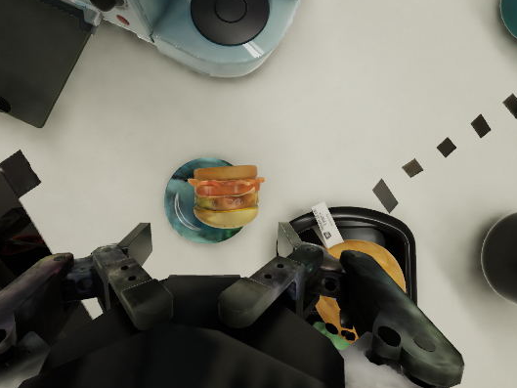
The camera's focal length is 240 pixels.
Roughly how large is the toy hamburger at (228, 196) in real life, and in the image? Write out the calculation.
True span ≈ 6.4 cm
Edge pixels: (194, 199), (258, 195)
Apparent span = √((258 - 194)² + (199 - 195)²) = 64 px
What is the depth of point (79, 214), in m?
0.290
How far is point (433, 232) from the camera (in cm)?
28.9
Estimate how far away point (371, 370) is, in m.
0.065
